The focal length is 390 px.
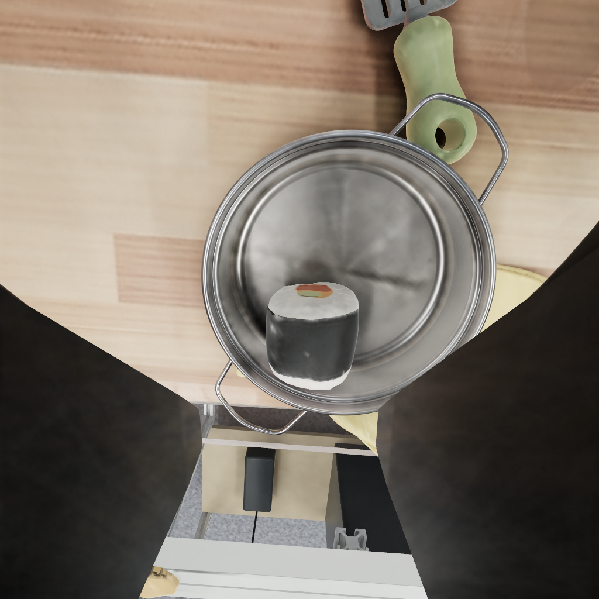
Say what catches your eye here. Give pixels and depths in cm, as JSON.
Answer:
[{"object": "sushi", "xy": [329, 331], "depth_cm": 13.0}]

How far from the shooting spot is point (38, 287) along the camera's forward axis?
0.553 ft

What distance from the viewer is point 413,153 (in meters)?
0.118

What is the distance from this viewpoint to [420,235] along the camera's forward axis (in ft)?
0.493

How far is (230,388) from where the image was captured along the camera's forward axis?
183 millimetres

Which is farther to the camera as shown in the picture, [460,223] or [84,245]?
[84,245]

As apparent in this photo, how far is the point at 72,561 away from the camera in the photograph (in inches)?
1.84

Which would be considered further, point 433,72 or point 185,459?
point 433,72

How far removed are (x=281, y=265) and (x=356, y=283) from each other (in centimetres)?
3.2

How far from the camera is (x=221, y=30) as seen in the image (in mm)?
138

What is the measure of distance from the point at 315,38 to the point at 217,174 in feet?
0.198

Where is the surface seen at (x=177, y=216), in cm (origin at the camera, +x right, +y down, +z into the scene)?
(-5.0, -3.4, 15.8)

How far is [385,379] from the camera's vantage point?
0.151m

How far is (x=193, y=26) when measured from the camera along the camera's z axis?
5.43 inches

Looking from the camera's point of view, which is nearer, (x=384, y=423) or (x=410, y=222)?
(x=384, y=423)

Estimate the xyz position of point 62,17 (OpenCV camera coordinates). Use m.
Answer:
(-0.084, -0.101, 0.138)

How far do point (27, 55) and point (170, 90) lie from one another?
5.3 centimetres

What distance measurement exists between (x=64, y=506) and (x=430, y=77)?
0.144 metres
